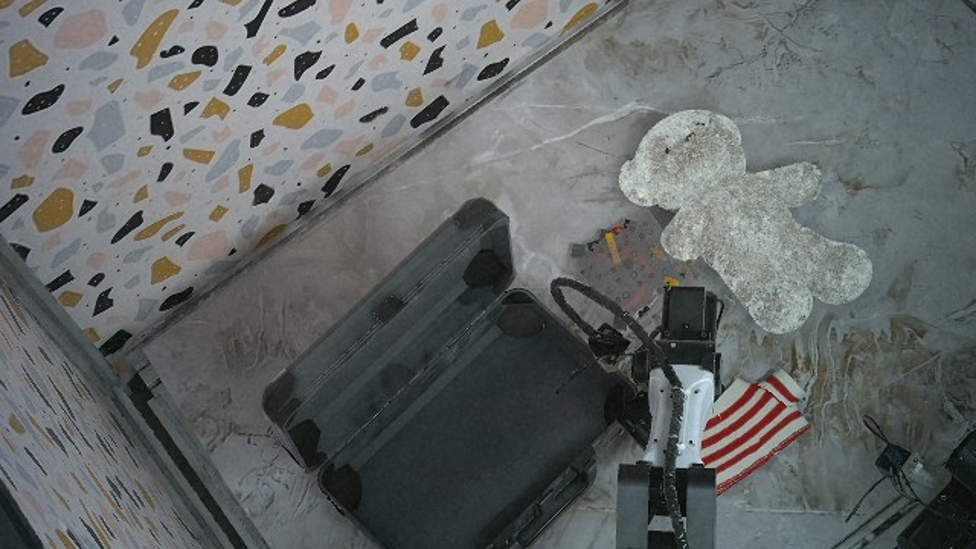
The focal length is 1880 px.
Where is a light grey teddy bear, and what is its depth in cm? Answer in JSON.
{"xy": [714, 197], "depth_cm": 223.9}
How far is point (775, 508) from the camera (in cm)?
215.1
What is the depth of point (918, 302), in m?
2.233
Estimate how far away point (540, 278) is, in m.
2.302
